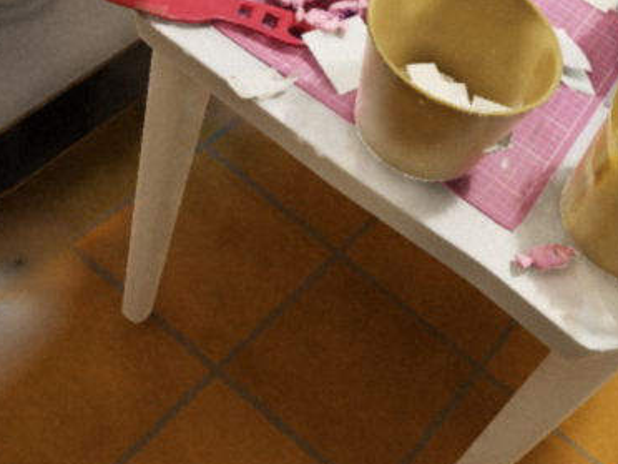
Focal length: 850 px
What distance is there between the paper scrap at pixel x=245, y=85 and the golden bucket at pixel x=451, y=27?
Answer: About 18.6 cm.
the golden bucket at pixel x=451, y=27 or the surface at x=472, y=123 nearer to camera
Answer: The surface at x=472, y=123.
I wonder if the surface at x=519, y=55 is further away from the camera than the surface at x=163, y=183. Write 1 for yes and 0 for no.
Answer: 0
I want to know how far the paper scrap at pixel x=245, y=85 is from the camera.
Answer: About 73.0 cm.
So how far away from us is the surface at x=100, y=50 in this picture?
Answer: About 128.5 cm.
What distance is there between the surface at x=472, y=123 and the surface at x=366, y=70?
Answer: About 9.8 cm.
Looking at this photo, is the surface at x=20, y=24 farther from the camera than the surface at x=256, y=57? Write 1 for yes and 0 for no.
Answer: 1
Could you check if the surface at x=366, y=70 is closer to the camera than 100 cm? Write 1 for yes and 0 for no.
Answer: 1
